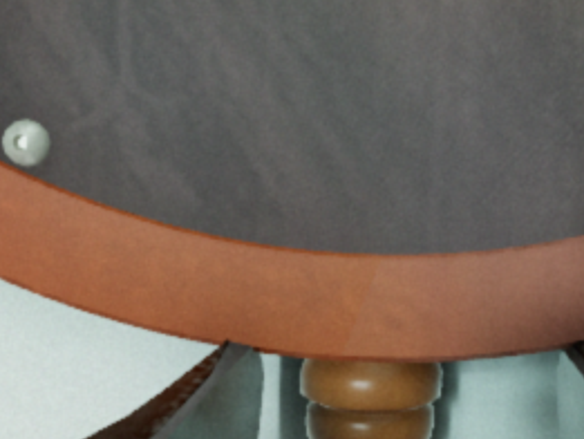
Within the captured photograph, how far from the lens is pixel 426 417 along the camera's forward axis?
148mm

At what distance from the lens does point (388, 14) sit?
13.9 centimetres

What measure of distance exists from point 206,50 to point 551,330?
75 mm

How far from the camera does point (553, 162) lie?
0.136 m

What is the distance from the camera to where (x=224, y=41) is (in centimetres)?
14.3

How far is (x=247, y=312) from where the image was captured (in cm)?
14.4

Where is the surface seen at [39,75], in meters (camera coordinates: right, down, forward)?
(-0.041, -0.024, 0.148)

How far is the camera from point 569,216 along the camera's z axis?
0.445 ft

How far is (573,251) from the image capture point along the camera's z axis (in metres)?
0.135

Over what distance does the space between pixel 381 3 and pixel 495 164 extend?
0.033 metres

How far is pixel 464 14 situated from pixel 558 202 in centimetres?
3.5

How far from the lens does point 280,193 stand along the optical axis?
0.143m

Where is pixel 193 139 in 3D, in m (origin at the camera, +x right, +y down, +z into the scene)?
(-0.016, -0.013, 0.145)

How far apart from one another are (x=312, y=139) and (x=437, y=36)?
2.7cm

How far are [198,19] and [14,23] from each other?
3.1cm

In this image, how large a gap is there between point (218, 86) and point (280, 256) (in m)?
0.030

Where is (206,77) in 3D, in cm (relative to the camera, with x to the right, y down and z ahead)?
(-1.4, -2.4, 14.4)

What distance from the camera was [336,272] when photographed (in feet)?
0.463
